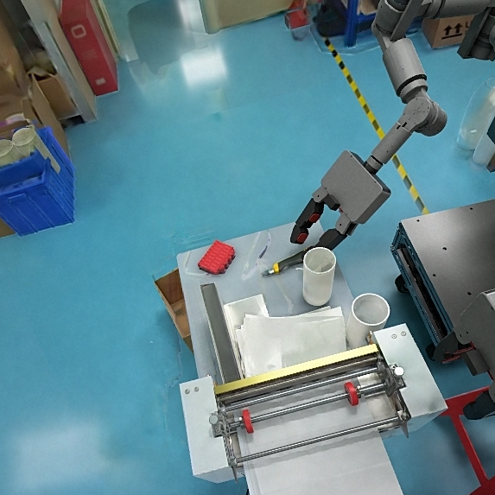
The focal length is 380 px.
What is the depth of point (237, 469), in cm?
81.5
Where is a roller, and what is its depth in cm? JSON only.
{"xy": [349, 388], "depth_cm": 79.8}
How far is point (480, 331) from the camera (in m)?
0.679
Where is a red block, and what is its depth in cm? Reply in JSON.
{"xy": [209, 262], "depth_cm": 125.2}
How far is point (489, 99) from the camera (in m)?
1.836
